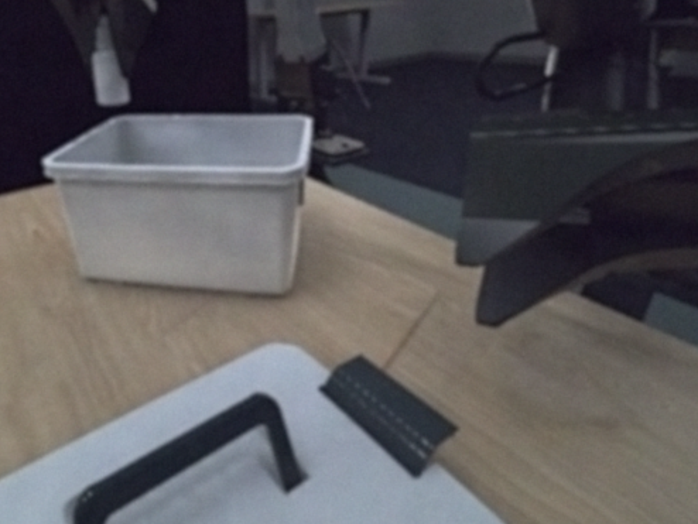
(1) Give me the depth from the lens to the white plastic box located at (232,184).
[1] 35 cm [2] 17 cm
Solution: [1] 35 cm
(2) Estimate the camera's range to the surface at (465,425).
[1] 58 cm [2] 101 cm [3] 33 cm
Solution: [3] 33 cm
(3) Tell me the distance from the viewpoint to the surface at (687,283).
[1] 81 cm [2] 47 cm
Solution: [2] 47 cm
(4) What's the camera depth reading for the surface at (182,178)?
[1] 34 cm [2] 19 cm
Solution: [1] 34 cm
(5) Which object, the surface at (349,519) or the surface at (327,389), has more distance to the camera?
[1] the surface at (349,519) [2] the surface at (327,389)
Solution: [2] the surface at (327,389)
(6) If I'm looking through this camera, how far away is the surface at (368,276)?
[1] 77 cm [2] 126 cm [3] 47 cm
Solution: [3] 47 cm
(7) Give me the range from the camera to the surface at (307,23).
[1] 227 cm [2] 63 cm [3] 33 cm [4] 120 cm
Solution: [2] 63 cm
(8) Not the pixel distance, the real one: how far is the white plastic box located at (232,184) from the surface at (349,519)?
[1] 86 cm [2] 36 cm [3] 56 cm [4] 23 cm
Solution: [4] 23 cm
